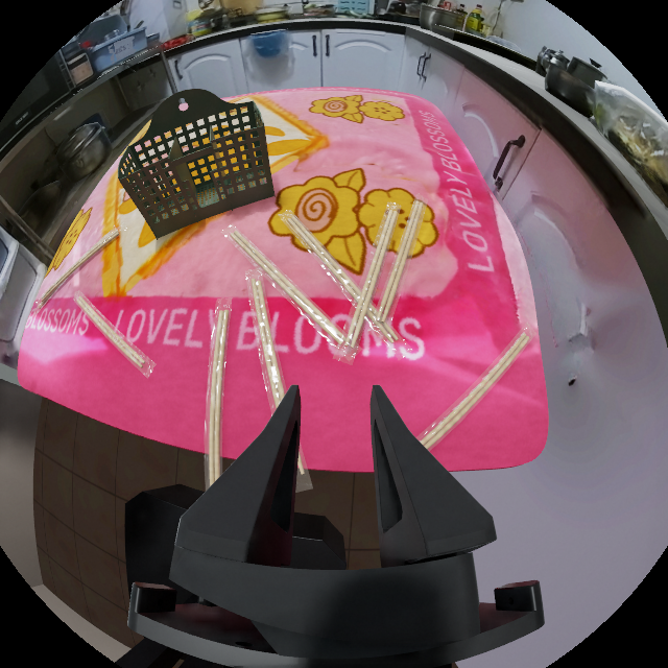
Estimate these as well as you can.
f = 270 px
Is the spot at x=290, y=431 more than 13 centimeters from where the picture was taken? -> no
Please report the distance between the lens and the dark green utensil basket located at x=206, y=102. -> 23.1 centimeters
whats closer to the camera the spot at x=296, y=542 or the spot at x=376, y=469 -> the spot at x=376, y=469
